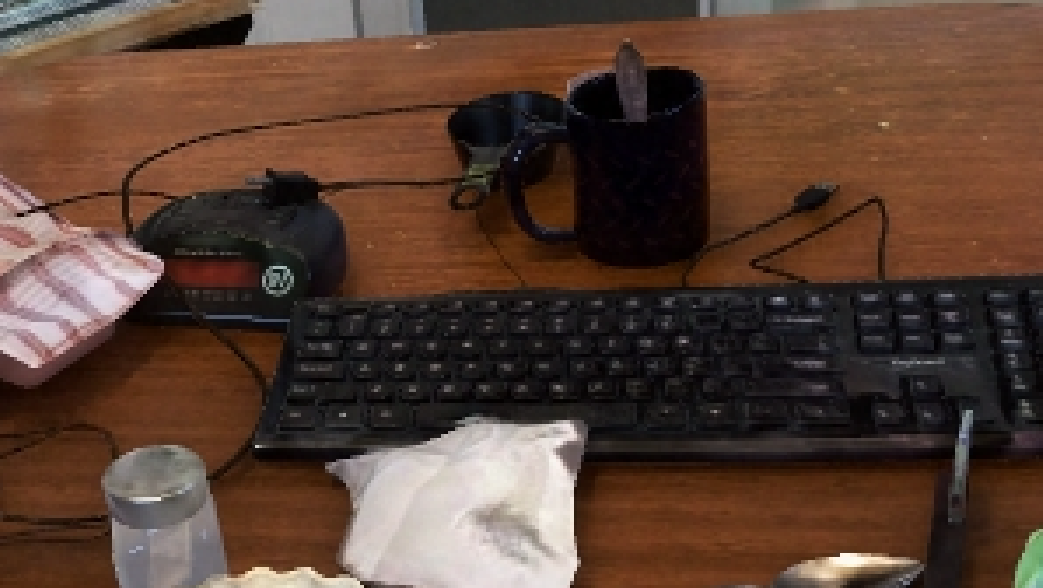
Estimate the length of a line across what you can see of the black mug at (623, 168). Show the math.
Actual size ~ 11.8 cm
Edge pixels: (504, 168), (709, 168)
Size in pixels = 709 - 504 = 205 px
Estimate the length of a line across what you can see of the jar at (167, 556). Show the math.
Actual size ~ 4.4 cm
Edge pixels: (115, 570), (223, 543)
Size in pixels = sqrt((223 - 115)**2 + (570 - 543)**2) = 111 px
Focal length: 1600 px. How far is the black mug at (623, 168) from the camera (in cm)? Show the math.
Distance = focal length * actual size / size in pixels = 1600 * 11.8 / 205 = 92.1 cm
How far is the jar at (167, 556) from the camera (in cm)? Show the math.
Distance = focal length * actual size / size in pixels = 1600 * 4.4 / 111 = 63.4 cm
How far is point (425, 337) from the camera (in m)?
0.872
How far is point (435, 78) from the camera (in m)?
1.261
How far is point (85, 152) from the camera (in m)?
1.235
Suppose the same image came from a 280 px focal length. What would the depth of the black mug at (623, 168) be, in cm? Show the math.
Distance = focal length * actual size / size in pixels = 280 * 11.8 / 205 = 16.1 cm
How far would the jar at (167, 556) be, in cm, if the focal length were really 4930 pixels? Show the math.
Distance = focal length * actual size / size in pixels = 4930 * 4.4 / 111 = 195.4 cm
